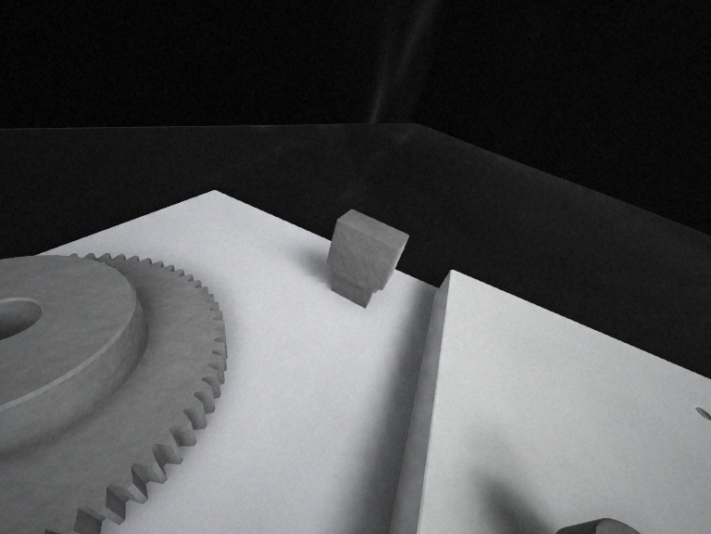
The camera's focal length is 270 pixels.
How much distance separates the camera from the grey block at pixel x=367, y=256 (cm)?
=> Looks like 8 cm.
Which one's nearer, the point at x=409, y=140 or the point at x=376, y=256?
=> Going with the point at x=376, y=256.
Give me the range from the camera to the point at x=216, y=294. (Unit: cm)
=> The depth is 8 cm.
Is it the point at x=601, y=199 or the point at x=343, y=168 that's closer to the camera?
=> The point at x=343, y=168, by the look of it.
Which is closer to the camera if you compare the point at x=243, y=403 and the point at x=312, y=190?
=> The point at x=243, y=403 sits closer.
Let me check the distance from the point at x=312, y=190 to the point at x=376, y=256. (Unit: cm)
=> roughly 11 cm
